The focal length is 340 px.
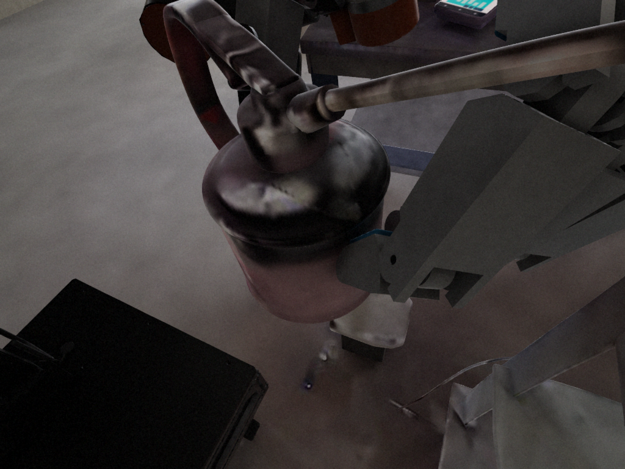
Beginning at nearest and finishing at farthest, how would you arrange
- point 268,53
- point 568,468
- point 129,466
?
point 268,53
point 568,468
point 129,466

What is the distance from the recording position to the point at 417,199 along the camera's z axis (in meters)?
0.092

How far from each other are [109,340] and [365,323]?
1.938ft

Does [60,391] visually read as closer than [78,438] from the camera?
No

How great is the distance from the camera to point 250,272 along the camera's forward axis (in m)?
0.149

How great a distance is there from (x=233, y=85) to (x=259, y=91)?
2.1 cm

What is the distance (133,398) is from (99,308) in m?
0.254

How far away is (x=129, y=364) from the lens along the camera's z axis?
71.1 cm

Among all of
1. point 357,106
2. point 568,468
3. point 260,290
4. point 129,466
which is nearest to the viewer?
point 357,106

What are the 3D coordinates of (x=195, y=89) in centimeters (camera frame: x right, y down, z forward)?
(-6.6, -8.2, 18.9)

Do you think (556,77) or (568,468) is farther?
(568,468)

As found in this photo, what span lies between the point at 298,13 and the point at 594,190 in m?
0.144

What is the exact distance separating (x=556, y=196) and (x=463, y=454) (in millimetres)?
836

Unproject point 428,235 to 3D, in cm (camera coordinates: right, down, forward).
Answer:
(3.0, 0.0, 8.6)

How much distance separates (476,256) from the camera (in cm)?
8.8

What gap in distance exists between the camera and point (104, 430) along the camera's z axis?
2.087 feet

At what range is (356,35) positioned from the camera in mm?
361

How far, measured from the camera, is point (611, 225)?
11.9 centimetres

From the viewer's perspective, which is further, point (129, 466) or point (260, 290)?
point (129, 466)

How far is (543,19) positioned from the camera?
0.066 m

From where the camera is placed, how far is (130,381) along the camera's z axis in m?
0.689

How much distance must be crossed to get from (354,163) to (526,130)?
0.218 ft

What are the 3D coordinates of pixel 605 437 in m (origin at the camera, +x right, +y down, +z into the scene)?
(0.415, 0.288, 0.476)
